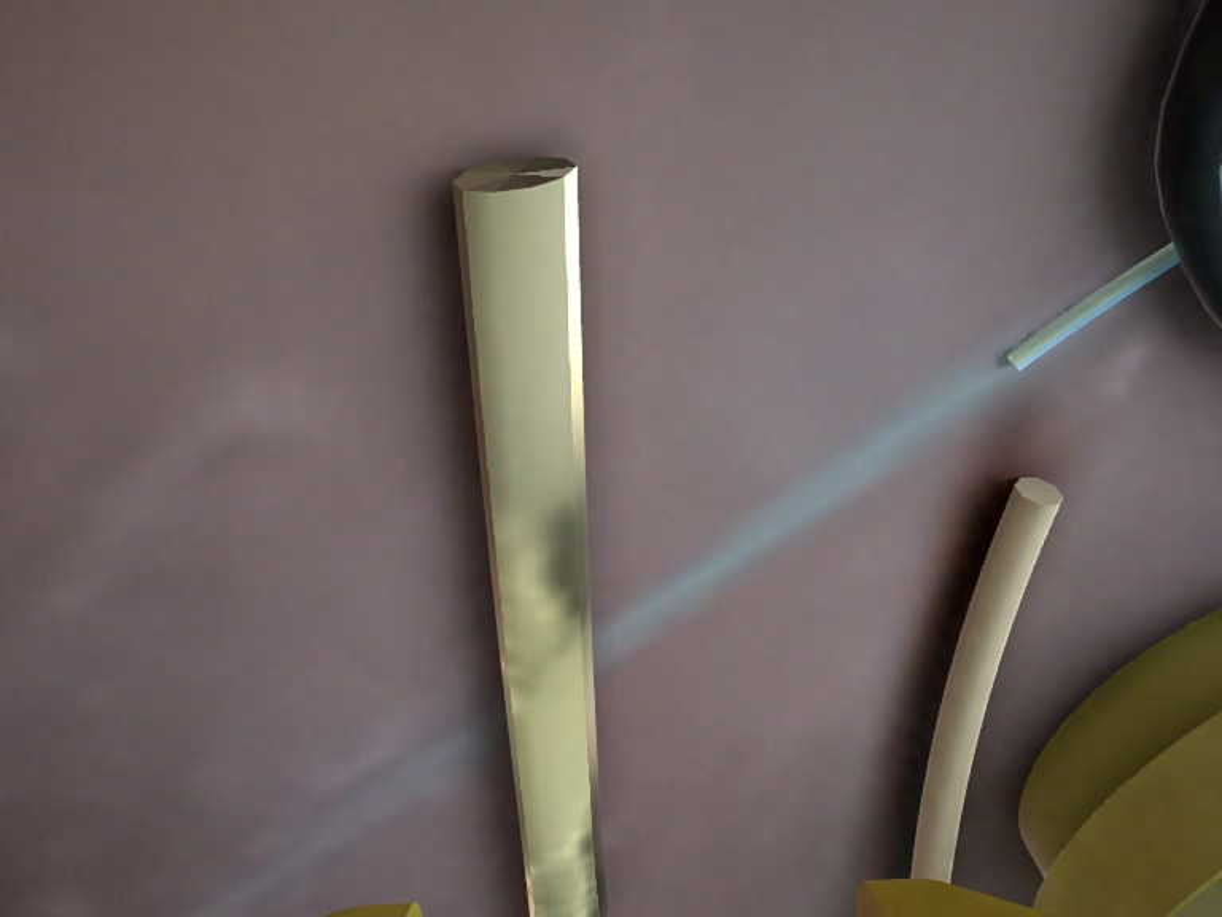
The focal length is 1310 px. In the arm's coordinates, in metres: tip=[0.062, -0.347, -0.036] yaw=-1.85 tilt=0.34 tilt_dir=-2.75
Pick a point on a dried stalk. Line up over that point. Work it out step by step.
Dried stalk: pixel (562, 825)
Going straight down, the gripper lands at: (480, 424)
Error right in the image ≈ 0.004 m
Error up in the image ≈ -0.073 m
Image right, in the arm's axes = (cos(yaw), sin(yaw)) = (cos(-1.85), sin(-1.85)) = (-0.276, -0.961)
Image up, in the arm's axes = (-sin(yaw), cos(yaw)) = (0.961, -0.276)
Move = error right × image right + error up × image up = 0.004 × (-0.276, -0.961) + (-0.073) × (0.961, -0.276) = (-0.071, 0.016) m
New position = tip + move = (0.062, -0.347) + (-0.071, 0.016) = (-0.009, -0.331) m
Length of the move = √((-0.071)² + 0.016²) = 0.073 m
Lined up before the move (within 0.02 m)? 0.073 ≥ 0.02, so no
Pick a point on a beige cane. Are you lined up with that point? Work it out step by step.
Beige cane: pixel (942, 777)
Going straight down, the gripper lands at: (480, 424)
Error right in the image ≈ 0.062 m
Error up in the image ≈ -0.082 m
Image right, in the arm's axes = (cos(yaw), sin(yaw)) = (cos(-1.85), sin(-1.85)) = (-0.276, -0.961)
Image up, in the arm's axes = (-sin(yaw), cos(yaw)) = (0.961, -0.276)
Move = error right × image right + error up × image up = 0.062 × (-0.276, -0.961) + (-0.082) × (0.961, -0.276) = (-0.096, -0.037) m
New position = tip + move = (0.062, -0.347) + (-0.096, -0.037) = (-0.034, -0.384) m
Length of the move = √((-0.096)² + (-0.037)²) = 0.103 m
Lined up (within 0.02 m)? 0.103 ≥ 0.02, so no
